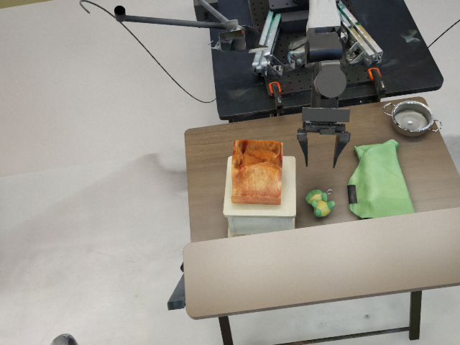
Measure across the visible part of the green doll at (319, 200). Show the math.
Actual size ≈ 6.1 cm
Opposite edges: (317, 189), (323, 216)
Size in the image = √((323 - 317)² + (216 - 189)²) = 28 px
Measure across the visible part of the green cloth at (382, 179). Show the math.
Actual size ≈ 12.9 cm
Opposite edges: (347, 186), (403, 176)
Size in the image = √((403 - 347)² + (186 - 176)²) = 57 px
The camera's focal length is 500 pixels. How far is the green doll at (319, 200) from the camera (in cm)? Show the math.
Distance from the camera = focal length × actual size / size in the image = 500 × 6.1 / 28 = 108.9 cm
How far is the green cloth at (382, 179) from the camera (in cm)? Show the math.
Distance from the camera = focal length × actual size / size in the image = 500 × 12.9 / 57 = 113.2 cm
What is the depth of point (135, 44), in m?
2.601
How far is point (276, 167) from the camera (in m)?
0.993
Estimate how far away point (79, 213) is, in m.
2.036
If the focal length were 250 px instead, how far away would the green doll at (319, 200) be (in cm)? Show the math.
Distance from the camera = focal length × actual size / size in the image = 250 × 6.1 / 28 = 54.5 cm
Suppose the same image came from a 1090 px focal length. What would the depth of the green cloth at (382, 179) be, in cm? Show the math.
Distance from the camera = focal length × actual size / size in the image = 1090 × 12.9 / 57 = 246.7 cm
